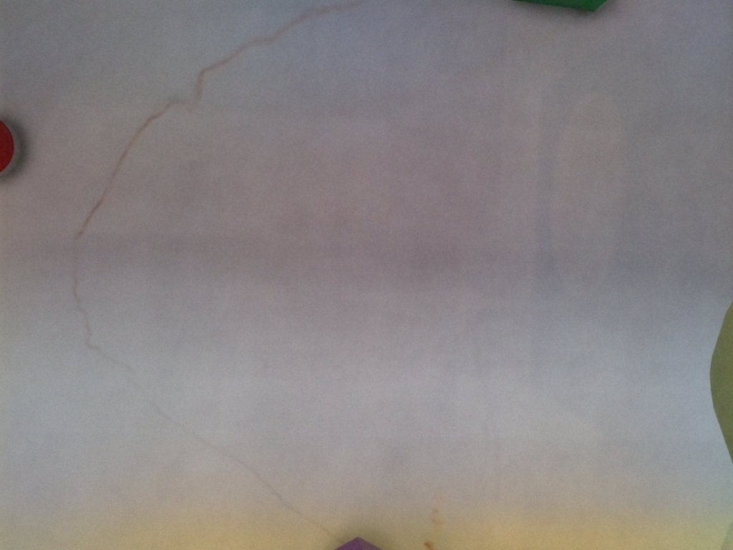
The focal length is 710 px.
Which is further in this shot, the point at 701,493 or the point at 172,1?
the point at 701,493

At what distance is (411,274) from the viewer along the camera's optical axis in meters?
0.266

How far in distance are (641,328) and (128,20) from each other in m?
0.222

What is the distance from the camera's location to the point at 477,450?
27.0 cm

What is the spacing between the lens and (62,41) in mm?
254

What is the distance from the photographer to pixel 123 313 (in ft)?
0.850

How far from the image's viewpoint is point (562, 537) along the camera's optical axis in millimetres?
274

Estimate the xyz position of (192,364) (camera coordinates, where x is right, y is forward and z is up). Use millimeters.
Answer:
(-64, 261, -33)

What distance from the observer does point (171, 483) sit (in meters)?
0.262

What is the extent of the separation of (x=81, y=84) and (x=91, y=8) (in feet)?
0.090

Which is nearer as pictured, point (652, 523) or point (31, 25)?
point (31, 25)

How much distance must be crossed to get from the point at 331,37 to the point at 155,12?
6.4cm

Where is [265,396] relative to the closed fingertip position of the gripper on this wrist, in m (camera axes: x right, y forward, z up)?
(-0.034, 0.185, -0.038)

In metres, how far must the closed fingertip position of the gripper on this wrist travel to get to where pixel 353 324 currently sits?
0.187

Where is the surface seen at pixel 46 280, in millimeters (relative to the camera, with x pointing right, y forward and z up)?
(-115, 257, -2)

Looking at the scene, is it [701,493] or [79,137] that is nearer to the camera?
[79,137]

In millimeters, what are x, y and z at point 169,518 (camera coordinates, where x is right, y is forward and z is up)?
(-73, 262, -90)

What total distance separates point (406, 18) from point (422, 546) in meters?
0.198

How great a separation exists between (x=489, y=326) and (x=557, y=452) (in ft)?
0.182

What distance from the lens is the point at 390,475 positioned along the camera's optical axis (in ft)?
0.879

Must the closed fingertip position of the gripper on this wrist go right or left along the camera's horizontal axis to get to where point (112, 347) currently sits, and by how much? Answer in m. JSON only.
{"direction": "left", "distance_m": 0.089}

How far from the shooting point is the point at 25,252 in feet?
0.839

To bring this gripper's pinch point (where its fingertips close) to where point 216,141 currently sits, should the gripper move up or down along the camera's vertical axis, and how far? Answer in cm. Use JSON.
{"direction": "up", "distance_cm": 5.5}

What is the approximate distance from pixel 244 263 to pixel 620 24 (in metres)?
0.168

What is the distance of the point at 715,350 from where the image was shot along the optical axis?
0.079 m
